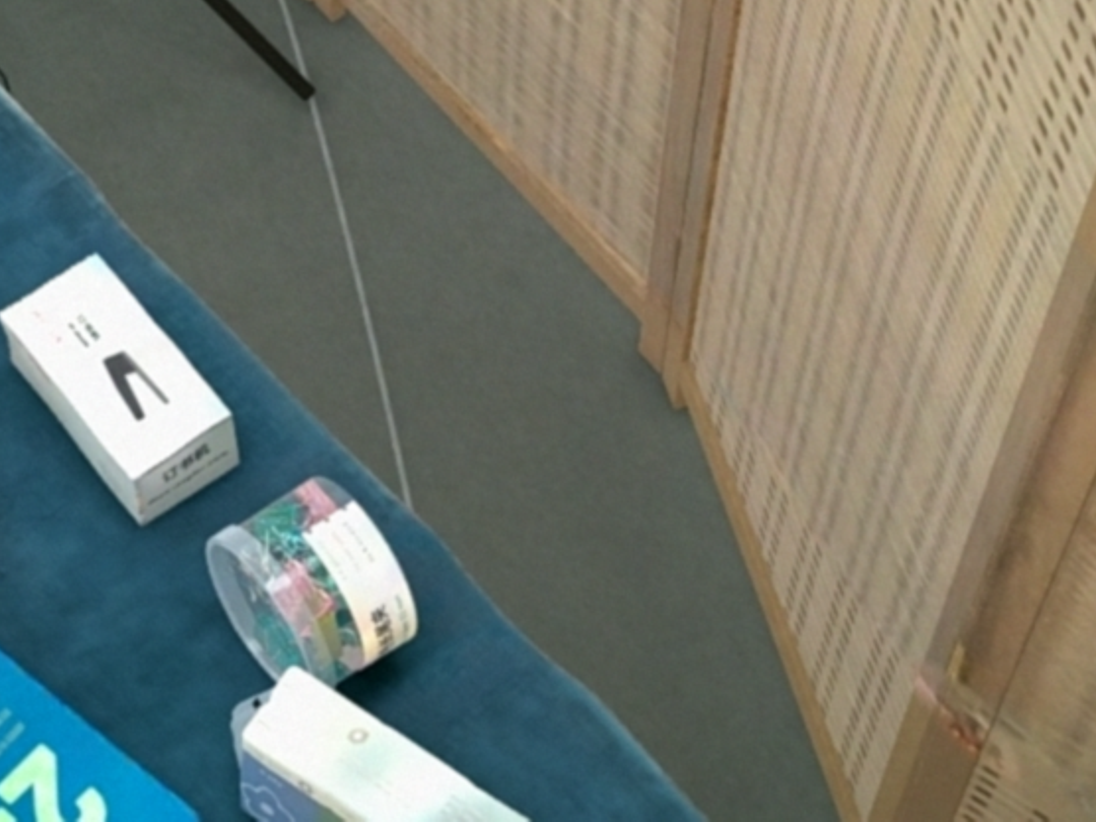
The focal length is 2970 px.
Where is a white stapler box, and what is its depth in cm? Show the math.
Position in the image: (158, 430)
Edges: (43, 286), (199, 488)
Apparent size = sqrt((199 - 43)^2 + (488 - 286)^2) = 255 px
Physical size ≈ 13.6 cm
Depth = focal length * physical size / apparent size = 2970 * 13.6 / 255 = 158.4 cm
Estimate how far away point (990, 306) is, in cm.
166.3
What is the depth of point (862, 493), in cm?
200.1
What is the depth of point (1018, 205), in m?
1.584
